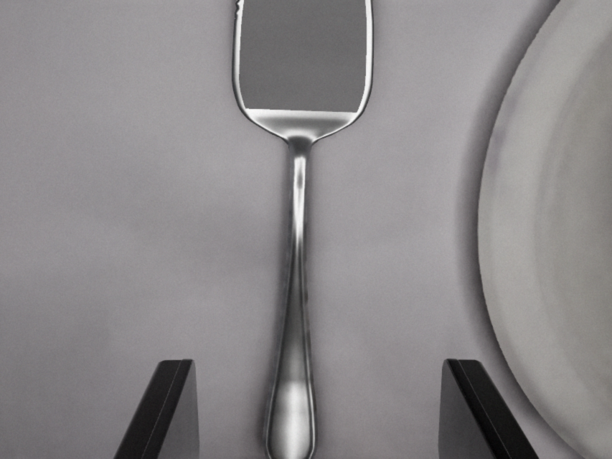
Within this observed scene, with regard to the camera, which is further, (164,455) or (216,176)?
(216,176)

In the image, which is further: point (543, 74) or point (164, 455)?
point (543, 74)

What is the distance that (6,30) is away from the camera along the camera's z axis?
194 mm

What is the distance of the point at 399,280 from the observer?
8.36 inches

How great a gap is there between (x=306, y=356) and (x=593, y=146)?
0.121m

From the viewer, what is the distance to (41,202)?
20.6cm

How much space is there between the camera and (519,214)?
193 millimetres

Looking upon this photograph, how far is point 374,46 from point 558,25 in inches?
2.20

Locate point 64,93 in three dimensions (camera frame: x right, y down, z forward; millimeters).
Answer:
(-80, -45, 199)

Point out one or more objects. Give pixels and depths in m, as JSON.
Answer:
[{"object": "steel cake server", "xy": [294, 77], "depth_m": 0.195}]

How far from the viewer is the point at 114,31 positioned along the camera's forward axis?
19.5 cm

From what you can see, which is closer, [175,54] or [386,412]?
[175,54]

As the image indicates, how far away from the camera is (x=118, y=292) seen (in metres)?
0.212

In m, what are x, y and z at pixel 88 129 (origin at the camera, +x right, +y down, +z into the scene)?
(-0.073, -0.033, 0.201)

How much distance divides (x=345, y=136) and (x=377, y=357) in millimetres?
80

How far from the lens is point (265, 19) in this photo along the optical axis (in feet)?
0.621

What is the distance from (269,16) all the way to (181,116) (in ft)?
0.143

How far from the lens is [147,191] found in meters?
0.205
